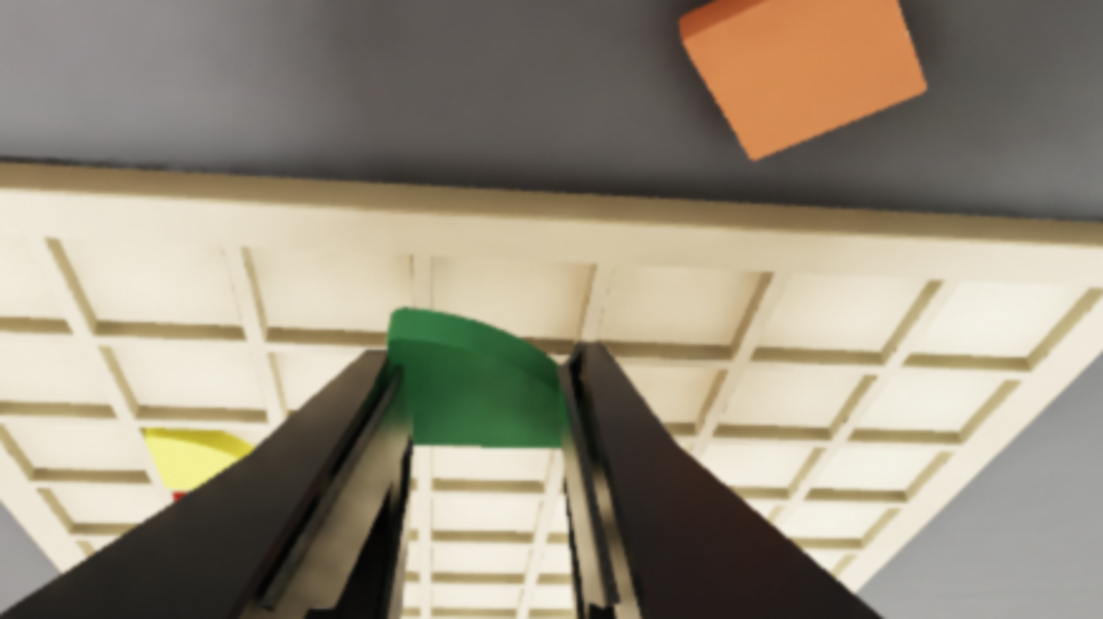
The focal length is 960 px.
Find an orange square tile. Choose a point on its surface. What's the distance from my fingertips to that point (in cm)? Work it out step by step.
Where the fingertips would meet: pixel (494, 398), depth ≈ 12.5 cm
Orange square tile: pixel (791, 23), depth ≈ 12.0 cm
Forward = object depth − fingertip depth = 12.0 − 12.5 = -0.5 cm
Right of the fingertips ≈ 3.7 cm
Down from the fingertips ≈ -4.7 cm
Total distance = √(forward² + right² + down²) = √((-0.5)² + 3.7² + (-4.7)²) = 6.0 cm
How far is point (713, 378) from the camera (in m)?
0.192
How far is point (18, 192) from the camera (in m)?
0.139
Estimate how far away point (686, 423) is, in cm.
20.6
